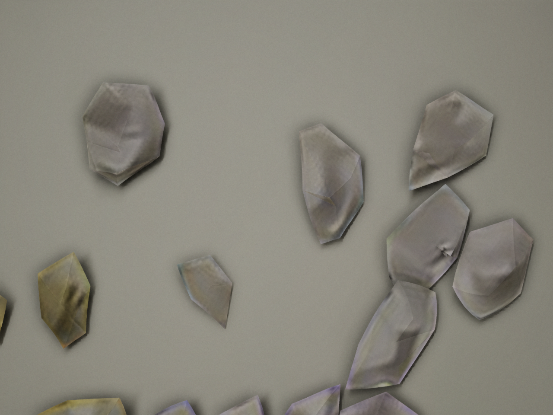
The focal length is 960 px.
Query: Depth estimate for the olive-yellow flake at (70, 287), please. I need it in centimetres.
Result: 29.1 cm
Query: What's the distance from my viewpoint to the grey paper scrap at (384, 361) in centimetres?
Result: 28.3 cm
Query: Work out how far the olive-yellow flake at (70, 287) is from the surface at (519, 239). I need it in centimetres.
Result: 13.6 cm
Query: Compute the norm of the vector from the grey paper scrap at (384, 361) to the surface at (492, 275). I need it in centimetres.
Result: 4.1 cm
